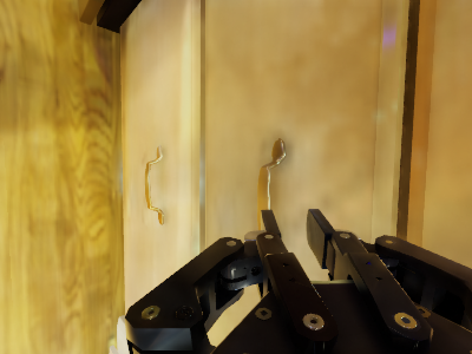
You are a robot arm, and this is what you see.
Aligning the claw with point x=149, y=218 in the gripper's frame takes 20.6 cm left and 12.0 cm down.
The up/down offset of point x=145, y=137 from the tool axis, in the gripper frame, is 2.5 cm up.
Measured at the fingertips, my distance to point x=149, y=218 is 37.5 cm.
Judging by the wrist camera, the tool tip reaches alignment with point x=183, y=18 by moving up.
